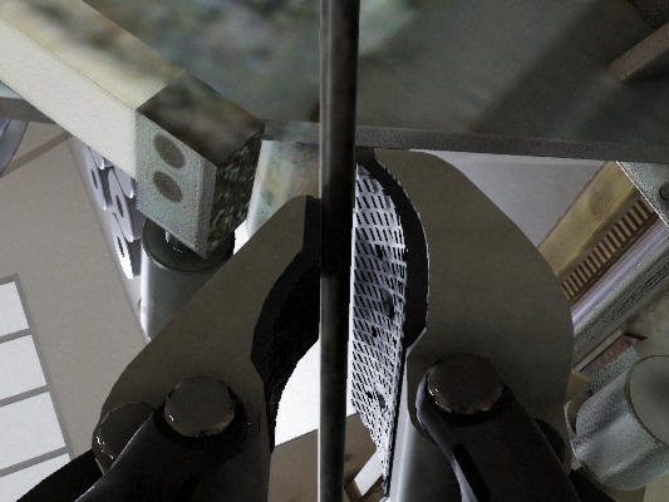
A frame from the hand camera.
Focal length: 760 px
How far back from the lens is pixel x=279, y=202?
317 mm.
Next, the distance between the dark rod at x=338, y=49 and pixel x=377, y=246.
31 mm.
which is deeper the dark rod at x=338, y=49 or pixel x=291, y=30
Pixel x=291, y=30.
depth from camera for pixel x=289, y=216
117 mm.
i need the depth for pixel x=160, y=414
85 mm.
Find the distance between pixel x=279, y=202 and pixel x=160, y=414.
235 mm.
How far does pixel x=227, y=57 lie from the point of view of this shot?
266 mm.
